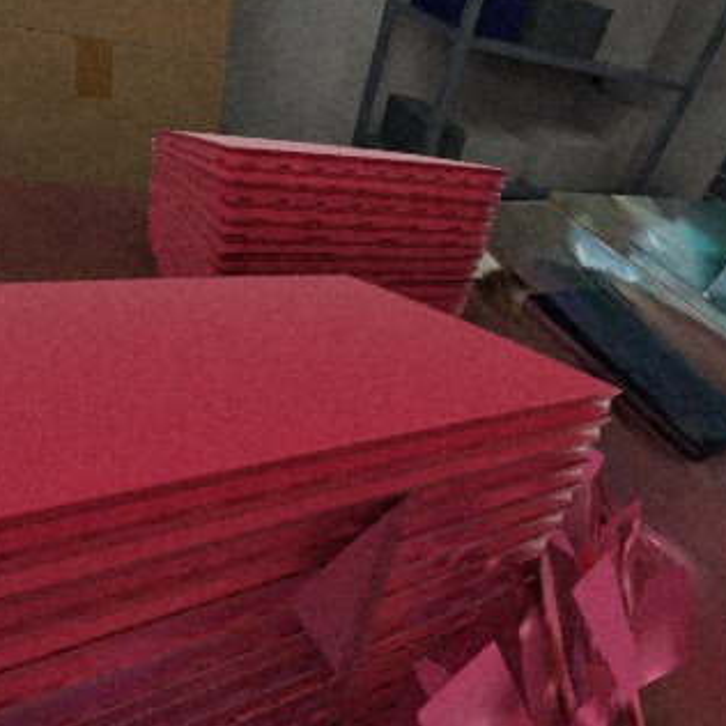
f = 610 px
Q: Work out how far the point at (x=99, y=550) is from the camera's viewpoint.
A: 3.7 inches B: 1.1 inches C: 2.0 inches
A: A
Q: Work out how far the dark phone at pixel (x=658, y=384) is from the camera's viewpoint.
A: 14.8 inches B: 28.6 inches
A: A
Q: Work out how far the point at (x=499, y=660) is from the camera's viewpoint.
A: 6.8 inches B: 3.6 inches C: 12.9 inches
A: B
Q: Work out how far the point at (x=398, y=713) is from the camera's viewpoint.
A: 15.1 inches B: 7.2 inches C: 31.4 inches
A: B
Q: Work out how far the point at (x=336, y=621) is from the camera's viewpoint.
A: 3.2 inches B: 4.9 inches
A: B
